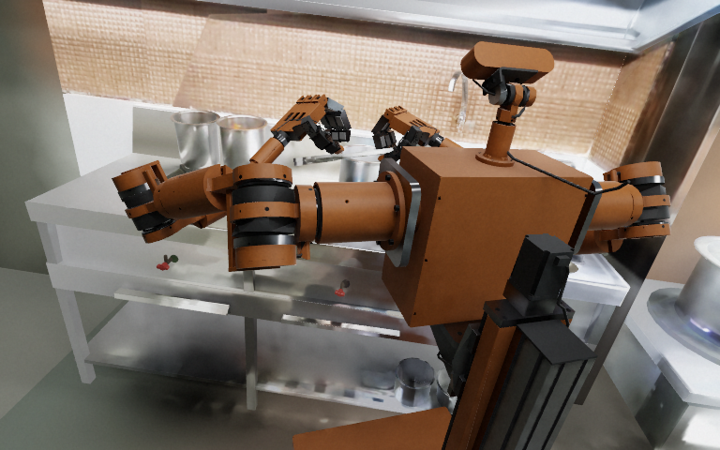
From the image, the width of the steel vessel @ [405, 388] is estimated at 16 cm.
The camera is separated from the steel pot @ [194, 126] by 167 cm.
